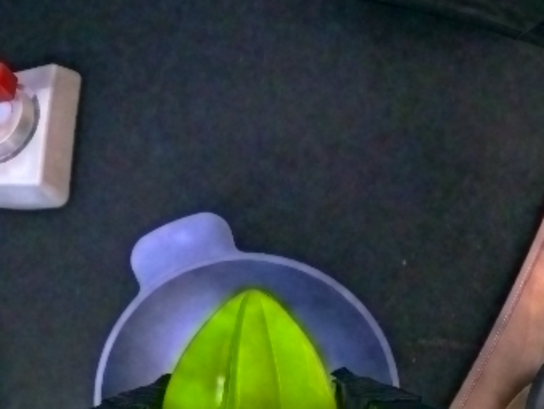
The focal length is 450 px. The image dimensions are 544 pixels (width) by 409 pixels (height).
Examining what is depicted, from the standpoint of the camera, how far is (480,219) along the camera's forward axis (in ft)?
0.760

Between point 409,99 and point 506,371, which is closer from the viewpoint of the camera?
point 506,371

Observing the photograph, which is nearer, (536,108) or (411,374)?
(411,374)

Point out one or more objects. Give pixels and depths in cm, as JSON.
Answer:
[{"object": "green toy vegetable", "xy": [269, 406], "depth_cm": 9.5}]

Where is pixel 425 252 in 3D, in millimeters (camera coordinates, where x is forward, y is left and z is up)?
(226, -80, -24)

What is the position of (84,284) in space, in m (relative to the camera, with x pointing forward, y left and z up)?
(0.217, 0.097, -0.040)

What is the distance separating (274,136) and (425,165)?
0.084 meters

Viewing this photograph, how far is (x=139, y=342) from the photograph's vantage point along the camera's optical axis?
186 millimetres

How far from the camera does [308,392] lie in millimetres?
100

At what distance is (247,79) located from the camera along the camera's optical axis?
24.7cm

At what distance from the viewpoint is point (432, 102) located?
0.812 feet

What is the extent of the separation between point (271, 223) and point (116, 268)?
8.2 centimetres

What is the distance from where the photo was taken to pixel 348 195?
0.232 meters

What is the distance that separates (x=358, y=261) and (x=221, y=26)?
156 millimetres

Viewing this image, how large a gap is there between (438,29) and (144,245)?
0.220m

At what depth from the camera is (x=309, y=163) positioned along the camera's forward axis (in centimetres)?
23.6

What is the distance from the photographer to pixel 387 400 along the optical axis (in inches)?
3.90
